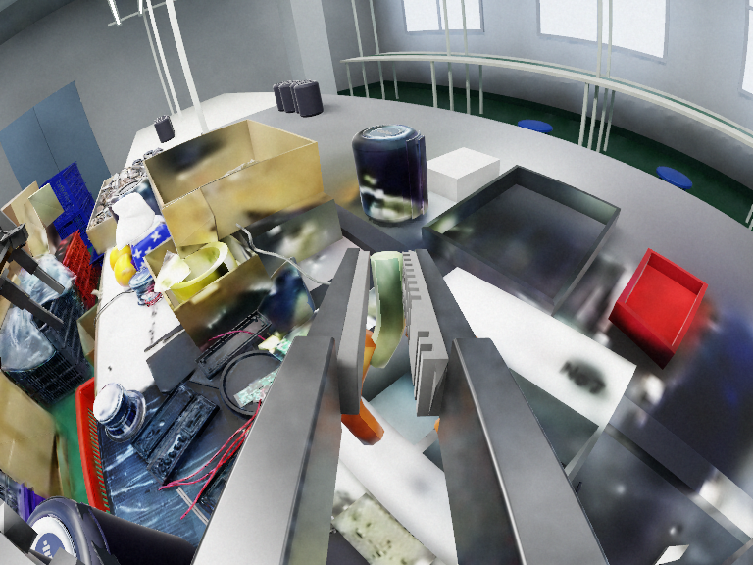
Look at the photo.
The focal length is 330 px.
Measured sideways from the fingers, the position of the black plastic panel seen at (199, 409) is 0.21 m to the left.
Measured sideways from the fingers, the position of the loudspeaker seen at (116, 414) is 0.32 m to the left.
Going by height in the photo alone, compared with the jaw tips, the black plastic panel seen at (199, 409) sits lower.
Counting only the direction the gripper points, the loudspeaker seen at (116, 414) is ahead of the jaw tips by 0.11 m.
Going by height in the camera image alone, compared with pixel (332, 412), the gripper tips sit higher.
